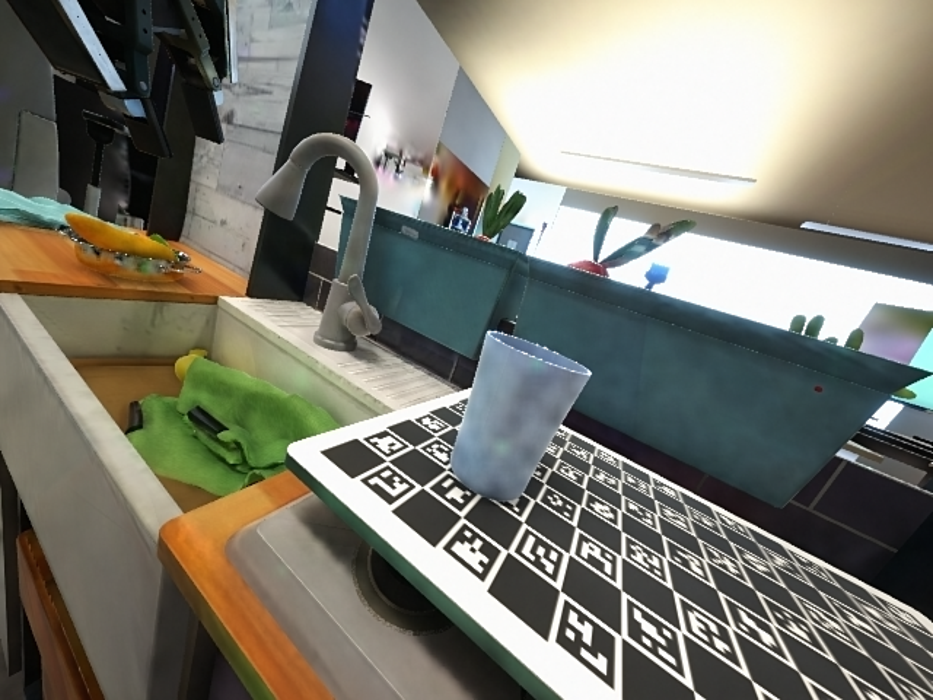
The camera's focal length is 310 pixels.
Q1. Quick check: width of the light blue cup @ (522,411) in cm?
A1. About 4.0 centimeters.

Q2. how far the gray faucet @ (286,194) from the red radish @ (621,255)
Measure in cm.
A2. About 34.0 centimeters.

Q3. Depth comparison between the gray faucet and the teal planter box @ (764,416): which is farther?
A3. The gray faucet.

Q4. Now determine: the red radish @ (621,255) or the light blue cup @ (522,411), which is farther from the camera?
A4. The red radish.

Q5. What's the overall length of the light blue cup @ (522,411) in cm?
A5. About 7.8 centimeters.

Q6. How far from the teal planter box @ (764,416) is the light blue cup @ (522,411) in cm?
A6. About 21.4 centimeters.

